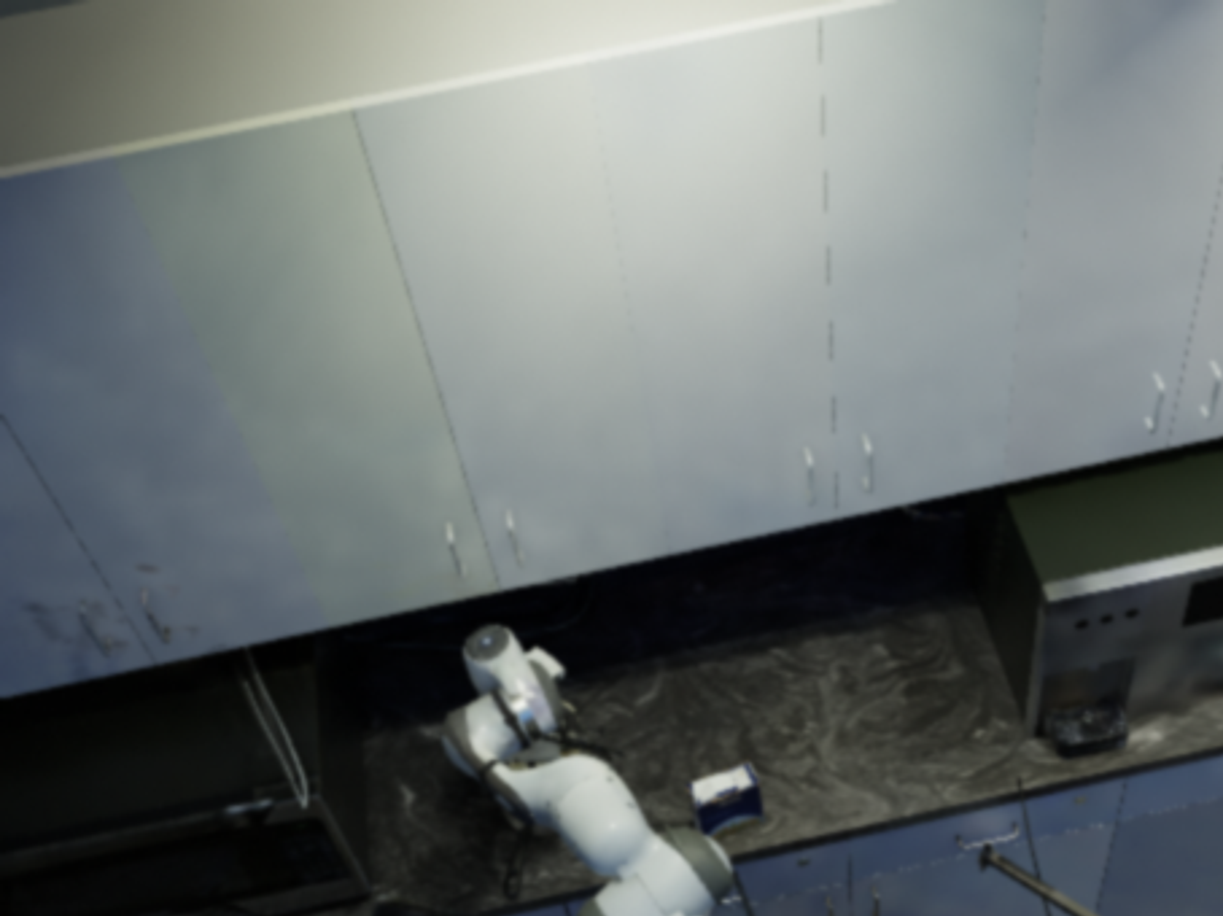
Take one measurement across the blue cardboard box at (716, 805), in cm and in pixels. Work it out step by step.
Physical size ≈ 11.8 cm
Edge pixels: (692, 815), (759, 790)
Apparent size = √((759 − 692)² + (815 − 790)²) = 72 px
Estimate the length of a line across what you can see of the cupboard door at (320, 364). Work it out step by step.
Physical size ≈ 26.5 cm
Edge pixels: (223, 394), (420, 334)
Apparent size = √((420 − 223)² + (394 − 334)²) = 206 px
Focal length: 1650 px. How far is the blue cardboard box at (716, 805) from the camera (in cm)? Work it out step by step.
Depth = focal length × physical size / apparent size = 1650 × 11.8 / 72 = 270.4 cm
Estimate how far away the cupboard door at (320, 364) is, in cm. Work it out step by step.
Depth = focal length × physical size / apparent size = 1650 × 26.5 / 206 = 212.3 cm
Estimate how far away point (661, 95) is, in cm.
189.8
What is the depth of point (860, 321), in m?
2.244
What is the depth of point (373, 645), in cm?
306.4
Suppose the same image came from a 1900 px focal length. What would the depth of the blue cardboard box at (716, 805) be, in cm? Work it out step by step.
Depth = focal length × physical size / apparent size = 1900 × 11.8 / 72 = 311.4 cm
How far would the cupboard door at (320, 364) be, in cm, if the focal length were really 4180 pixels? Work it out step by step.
Depth = focal length × physical size / apparent size = 4180 × 26.5 / 206 = 537.7 cm
